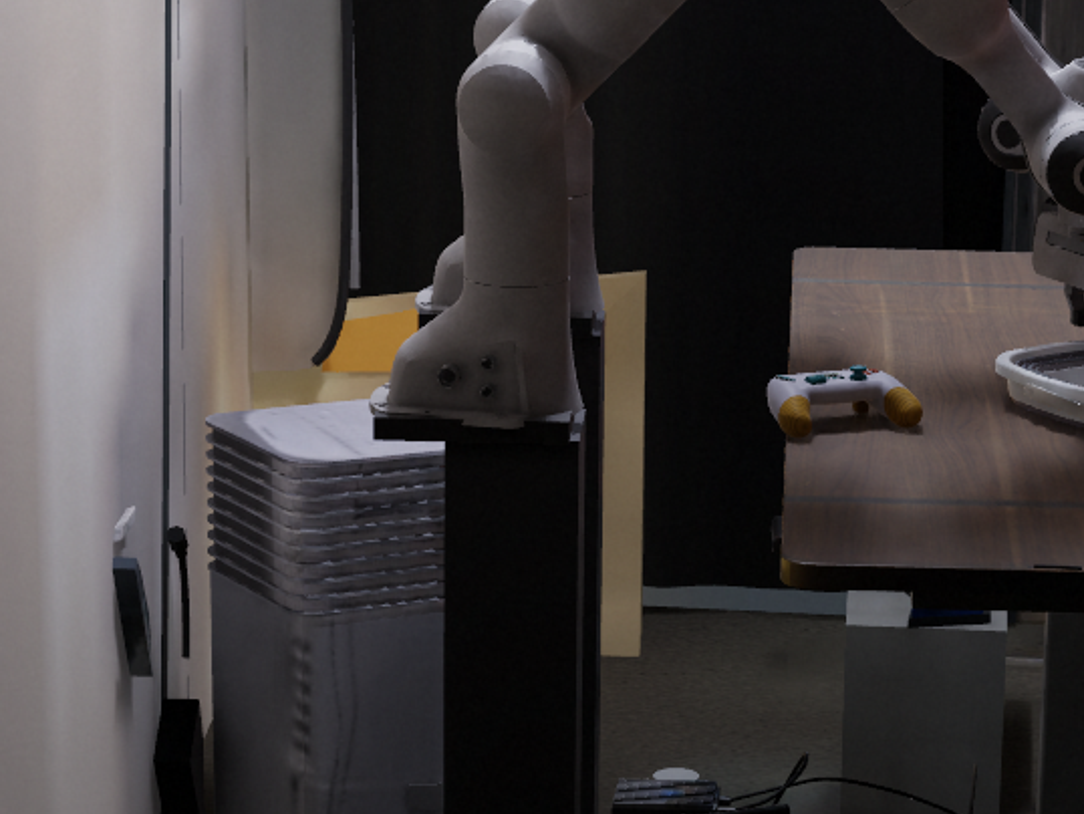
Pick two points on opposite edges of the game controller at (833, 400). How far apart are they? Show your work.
Actual size ≈ 15.4 cm
Edges: (769, 405), (912, 394)
Apparent size = √((912 − 769)² + (405 − 394)²) = 143 px
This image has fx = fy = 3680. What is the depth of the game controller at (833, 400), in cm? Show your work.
Distance from the camera = focal length × actual size ÷ apparent size = 3680 × 15.4 ÷ 143 = 396.3 cm
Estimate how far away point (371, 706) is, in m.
4.954
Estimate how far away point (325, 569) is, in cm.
487.4
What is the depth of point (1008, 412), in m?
3.961
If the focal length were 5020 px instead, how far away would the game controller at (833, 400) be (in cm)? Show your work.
Distance from the camera = focal length × actual size ÷ apparent size = 5020 × 15.4 ÷ 143 = 540.6 cm
